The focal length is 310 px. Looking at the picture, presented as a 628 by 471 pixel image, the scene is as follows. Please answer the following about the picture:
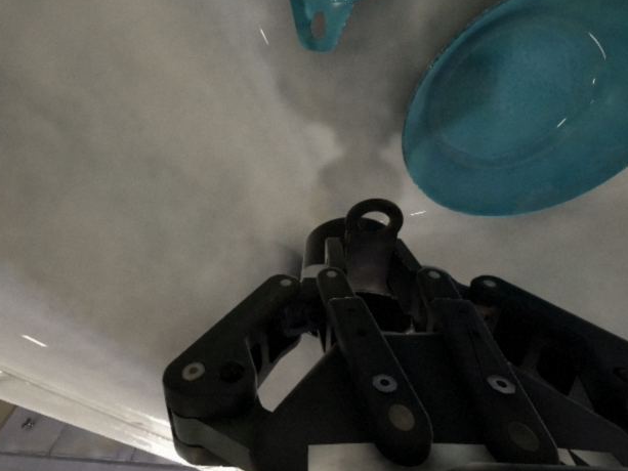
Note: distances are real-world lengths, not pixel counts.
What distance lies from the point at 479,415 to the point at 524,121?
22.8cm

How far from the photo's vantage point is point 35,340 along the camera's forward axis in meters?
0.09

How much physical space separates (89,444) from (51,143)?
43.77 inches

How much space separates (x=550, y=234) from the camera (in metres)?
0.25

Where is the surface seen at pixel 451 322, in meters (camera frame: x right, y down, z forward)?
(0.039, 0.024, 0.093)

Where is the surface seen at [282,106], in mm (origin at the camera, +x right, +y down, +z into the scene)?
(-25, -98, 227)

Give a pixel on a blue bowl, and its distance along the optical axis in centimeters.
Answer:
(486,145), 24.0 centimeters

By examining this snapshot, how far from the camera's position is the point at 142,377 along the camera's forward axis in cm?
11.7

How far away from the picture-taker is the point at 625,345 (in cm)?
9.2

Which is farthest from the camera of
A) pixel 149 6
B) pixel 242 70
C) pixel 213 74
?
pixel 242 70

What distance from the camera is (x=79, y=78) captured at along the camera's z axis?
0.10m

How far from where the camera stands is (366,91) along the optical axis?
0.22m

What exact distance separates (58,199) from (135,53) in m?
0.08

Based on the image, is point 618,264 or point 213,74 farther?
point 618,264

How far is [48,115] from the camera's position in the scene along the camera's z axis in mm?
95

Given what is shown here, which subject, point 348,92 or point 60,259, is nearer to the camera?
point 60,259

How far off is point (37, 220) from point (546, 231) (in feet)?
1.01

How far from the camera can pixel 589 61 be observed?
0.637 feet
